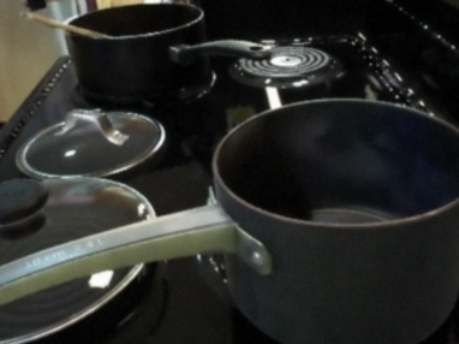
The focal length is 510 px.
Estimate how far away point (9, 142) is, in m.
0.66
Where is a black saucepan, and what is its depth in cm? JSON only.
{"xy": [173, 49], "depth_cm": 69.9}
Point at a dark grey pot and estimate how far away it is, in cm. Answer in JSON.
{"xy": [290, 226], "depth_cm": 28.5}
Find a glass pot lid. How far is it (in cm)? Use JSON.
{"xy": [111, 136], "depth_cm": 60.7}
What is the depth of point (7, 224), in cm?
37.2
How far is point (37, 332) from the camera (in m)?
0.34
